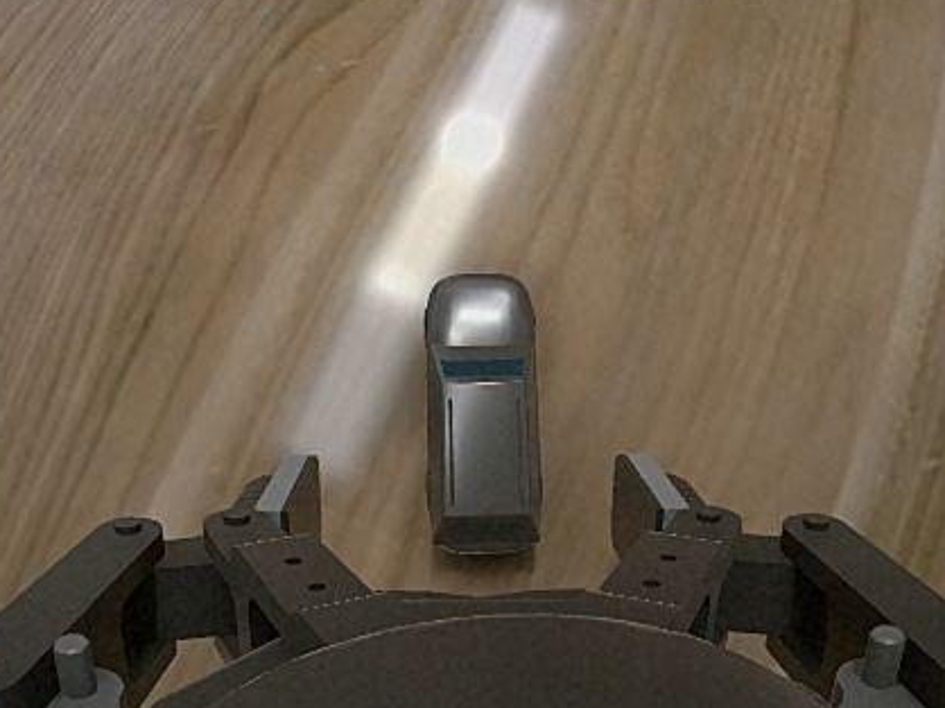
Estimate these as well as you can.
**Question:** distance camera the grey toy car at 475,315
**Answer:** 22.7 centimeters

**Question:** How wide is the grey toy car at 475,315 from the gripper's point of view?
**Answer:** 2.7 centimeters

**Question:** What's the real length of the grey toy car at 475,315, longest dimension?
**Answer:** 7.3 centimeters

